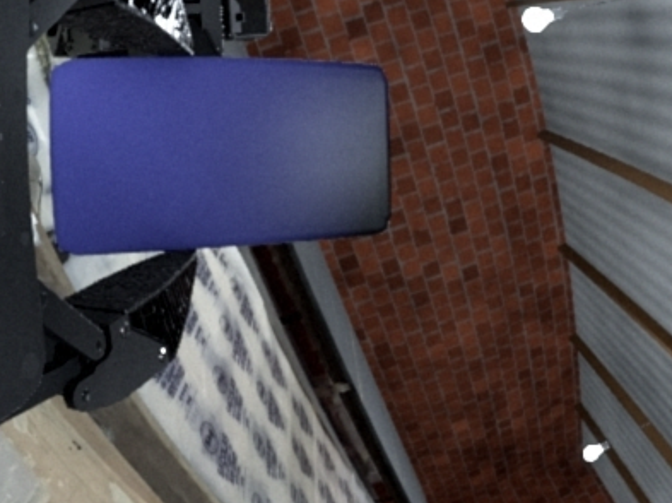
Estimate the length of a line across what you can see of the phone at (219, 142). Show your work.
Actual size ≈ 7.7 cm
Edge pixels: (217, 56), (222, 247)
Size in pixels = √((222 - 217)² + (247 - 56)²) = 191 px
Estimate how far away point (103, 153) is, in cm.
16.2
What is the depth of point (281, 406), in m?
1.418
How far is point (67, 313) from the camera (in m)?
0.094
